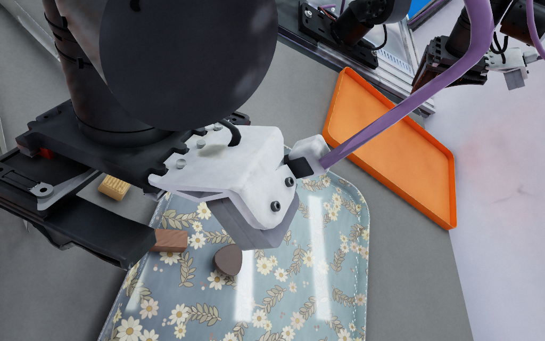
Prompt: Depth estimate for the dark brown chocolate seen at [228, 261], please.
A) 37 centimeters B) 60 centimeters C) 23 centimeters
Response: A) 37 centimeters

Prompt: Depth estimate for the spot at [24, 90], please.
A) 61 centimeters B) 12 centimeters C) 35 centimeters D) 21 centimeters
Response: C) 35 centimeters

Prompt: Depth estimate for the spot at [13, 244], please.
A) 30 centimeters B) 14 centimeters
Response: A) 30 centimeters

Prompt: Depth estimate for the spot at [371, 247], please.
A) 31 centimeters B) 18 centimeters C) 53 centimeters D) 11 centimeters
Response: C) 53 centimeters

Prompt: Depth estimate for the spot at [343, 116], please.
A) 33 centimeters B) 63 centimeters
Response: B) 63 centimeters

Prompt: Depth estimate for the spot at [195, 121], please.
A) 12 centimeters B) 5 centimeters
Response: A) 12 centimeters

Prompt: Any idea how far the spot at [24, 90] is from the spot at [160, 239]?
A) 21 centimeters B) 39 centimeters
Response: A) 21 centimeters

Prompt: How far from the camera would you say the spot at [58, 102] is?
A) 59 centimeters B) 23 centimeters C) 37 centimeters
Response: C) 37 centimeters

